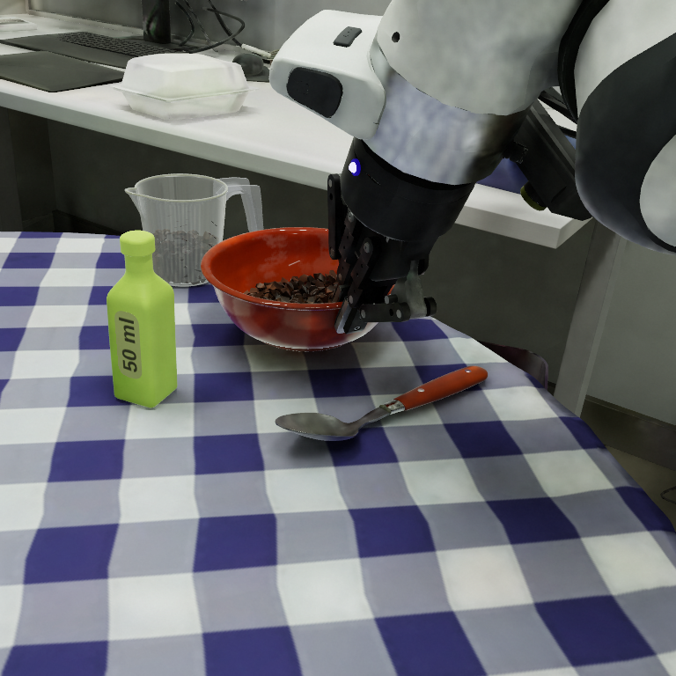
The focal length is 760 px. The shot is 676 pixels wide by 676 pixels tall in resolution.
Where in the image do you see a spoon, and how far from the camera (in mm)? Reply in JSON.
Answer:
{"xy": [319, 431], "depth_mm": 510}

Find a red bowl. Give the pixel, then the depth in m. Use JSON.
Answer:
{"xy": [280, 254], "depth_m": 0.670}

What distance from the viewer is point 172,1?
2018 mm

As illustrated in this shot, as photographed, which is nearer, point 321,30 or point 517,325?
point 321,30

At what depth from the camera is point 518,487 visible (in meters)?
0.478

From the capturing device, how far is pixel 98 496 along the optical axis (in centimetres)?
44.5

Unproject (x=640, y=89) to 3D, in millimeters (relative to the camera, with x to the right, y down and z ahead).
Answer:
(107, -88, 270)

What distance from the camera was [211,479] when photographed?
466 millimetres

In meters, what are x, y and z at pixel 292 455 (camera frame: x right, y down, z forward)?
(-0.029, 0.076, 0.492)

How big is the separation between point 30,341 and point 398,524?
33.6 cm

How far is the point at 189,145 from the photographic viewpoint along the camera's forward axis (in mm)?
1171

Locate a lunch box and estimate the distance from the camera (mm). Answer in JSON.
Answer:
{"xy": [187, 95], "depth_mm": 1239}

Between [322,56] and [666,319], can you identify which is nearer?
[322,56]

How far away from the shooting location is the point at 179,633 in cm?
36.4

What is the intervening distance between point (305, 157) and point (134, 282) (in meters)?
0.665

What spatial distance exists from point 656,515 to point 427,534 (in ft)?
0.479

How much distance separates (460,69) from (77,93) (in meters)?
1.208

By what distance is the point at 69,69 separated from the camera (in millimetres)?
1543

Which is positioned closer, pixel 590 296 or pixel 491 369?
pixel 491 369

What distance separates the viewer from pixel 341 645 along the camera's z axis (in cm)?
36.3

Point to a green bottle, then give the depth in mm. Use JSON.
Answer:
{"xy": [137, 372], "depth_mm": 516}
